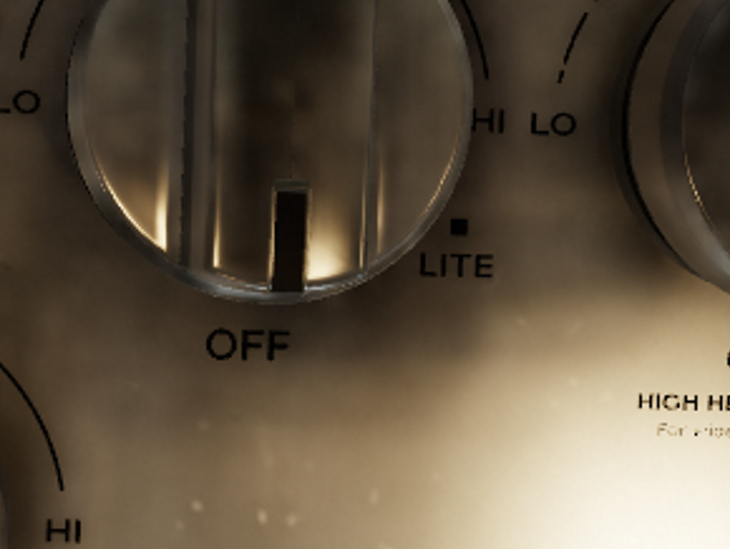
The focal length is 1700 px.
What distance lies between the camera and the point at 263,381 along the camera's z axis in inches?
7.84

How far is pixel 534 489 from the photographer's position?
0.668 ft

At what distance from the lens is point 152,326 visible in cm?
19.7

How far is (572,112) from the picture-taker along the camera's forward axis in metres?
0.201

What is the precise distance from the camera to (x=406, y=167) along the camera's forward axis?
0.176 metres

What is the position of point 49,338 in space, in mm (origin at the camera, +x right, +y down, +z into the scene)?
(-36, 7, 196)

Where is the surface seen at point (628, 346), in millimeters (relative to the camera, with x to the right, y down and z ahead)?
(31, 9, 203)

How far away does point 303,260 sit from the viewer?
6.30 inches

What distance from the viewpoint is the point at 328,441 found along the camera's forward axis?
200 millimetres

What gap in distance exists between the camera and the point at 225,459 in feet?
0.654

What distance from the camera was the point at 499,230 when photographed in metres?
0.201
